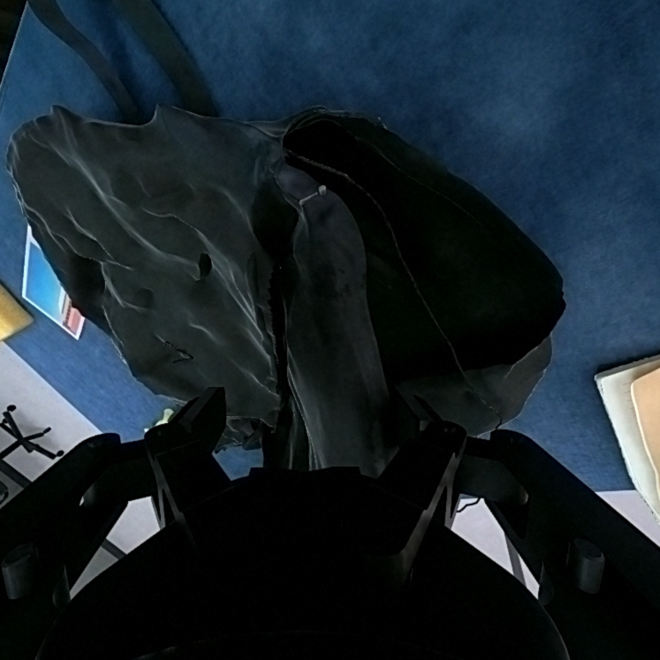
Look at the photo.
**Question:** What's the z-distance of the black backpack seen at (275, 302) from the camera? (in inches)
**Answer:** Close to 6.5 in.

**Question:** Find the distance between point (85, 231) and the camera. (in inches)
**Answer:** Its depth is about 8.3 in.

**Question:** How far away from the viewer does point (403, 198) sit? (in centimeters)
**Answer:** It's about 15.3 cm away.

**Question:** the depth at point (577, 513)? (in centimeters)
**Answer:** Somewhere near 7.0 cm.

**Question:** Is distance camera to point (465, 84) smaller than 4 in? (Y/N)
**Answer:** N

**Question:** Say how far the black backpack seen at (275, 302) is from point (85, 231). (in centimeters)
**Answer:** Just about 18.0 cm.

